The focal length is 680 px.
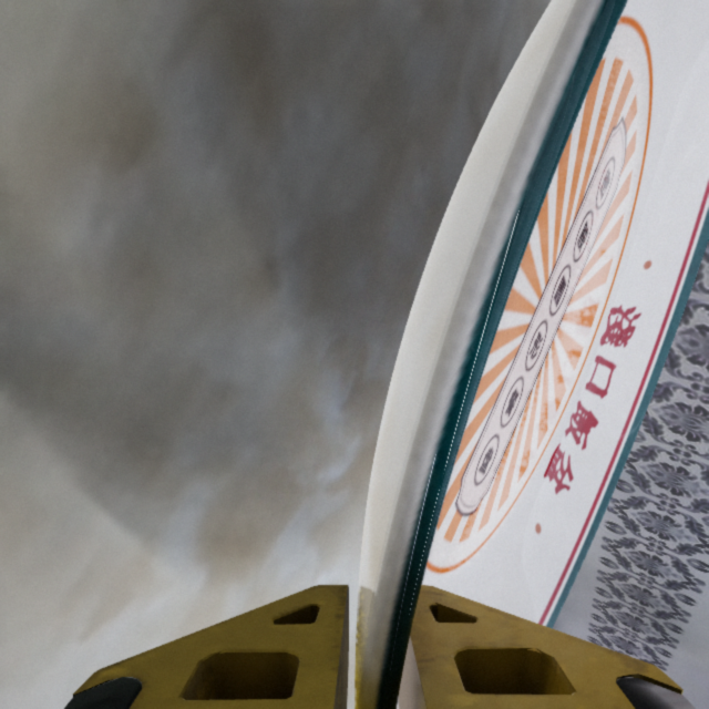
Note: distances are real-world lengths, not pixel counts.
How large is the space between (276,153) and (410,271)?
0.073 m

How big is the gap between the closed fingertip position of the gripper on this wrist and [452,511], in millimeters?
47

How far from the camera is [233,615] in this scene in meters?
0.192

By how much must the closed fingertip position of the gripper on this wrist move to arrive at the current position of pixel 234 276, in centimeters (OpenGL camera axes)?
(-2.8, 5.4, -4.6)

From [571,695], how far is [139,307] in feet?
0.317

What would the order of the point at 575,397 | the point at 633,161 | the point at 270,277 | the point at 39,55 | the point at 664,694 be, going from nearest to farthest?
the point at 664,694 → the point at 39,55 → the point at 270,277 → the point at 633,161 → the point at 575,397

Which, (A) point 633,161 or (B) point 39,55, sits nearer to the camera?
(B) point 39,55

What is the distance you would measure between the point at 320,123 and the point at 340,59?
0.014 meters

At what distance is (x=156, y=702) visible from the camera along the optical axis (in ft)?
0.213

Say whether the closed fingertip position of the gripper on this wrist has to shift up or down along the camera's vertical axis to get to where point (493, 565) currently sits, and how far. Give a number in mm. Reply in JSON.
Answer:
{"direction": "down", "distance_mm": 21}

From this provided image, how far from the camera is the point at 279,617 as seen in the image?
84 millimetres

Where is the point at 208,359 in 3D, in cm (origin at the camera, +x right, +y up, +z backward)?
(-3.2, -0.1, -14.8)

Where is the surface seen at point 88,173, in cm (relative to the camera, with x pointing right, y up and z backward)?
(-4.3, 2.9, -11.0)

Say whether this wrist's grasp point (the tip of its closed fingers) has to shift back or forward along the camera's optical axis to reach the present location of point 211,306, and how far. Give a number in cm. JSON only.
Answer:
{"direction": "forward", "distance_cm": 4.3}

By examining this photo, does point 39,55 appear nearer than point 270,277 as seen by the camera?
Yes

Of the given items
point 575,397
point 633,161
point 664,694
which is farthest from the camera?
point 575,397

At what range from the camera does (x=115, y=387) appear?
0.426 ft

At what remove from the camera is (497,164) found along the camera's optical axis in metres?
0.063

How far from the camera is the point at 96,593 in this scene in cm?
14.5

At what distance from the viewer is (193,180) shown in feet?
0.419

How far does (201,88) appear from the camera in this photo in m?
0.122

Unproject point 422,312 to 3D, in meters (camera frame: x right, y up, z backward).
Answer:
(0.007, 0.005, -0.075)

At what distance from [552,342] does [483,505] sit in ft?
0.142

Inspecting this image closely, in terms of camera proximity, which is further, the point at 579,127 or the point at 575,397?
the point at 575,397

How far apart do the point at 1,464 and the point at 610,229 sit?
0.509 ft

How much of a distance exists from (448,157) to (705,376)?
0.205 meters

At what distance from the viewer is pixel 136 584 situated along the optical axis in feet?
0.505
